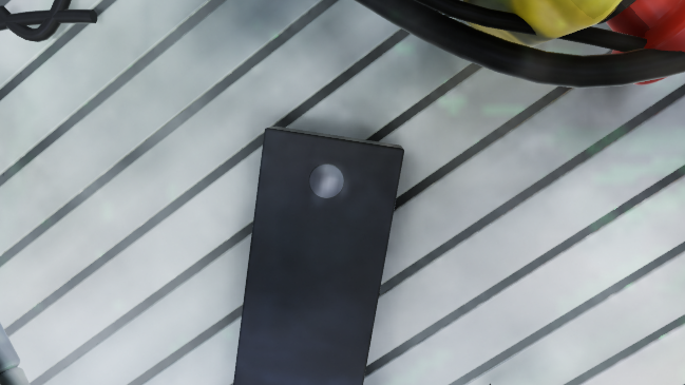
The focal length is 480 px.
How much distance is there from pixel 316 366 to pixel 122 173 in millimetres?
127

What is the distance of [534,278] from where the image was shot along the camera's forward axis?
0.22m

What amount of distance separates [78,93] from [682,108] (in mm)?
267

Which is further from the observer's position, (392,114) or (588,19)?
(392,114)

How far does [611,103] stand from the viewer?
0.20 metres

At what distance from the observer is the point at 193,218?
0.744 ft

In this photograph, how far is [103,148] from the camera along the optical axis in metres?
0.22

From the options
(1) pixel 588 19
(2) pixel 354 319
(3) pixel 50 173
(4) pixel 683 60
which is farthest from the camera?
(3) pixel 50 173

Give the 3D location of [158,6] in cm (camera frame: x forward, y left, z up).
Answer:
(21.1, 8.2, 8.2)

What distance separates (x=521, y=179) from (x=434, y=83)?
0.190ft

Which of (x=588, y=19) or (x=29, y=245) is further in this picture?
(x=29, y=245)

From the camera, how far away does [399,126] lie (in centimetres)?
21.4

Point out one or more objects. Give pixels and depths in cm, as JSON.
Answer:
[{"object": "black bar", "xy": [340, 229], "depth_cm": 20.0}]

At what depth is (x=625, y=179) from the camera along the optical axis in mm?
210

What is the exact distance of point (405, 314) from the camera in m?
0.23

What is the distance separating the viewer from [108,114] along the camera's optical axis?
0.22 metres

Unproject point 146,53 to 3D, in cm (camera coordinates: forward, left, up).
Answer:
(21.6, 8.9, 6.3)

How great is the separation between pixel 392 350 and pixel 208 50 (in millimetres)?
165
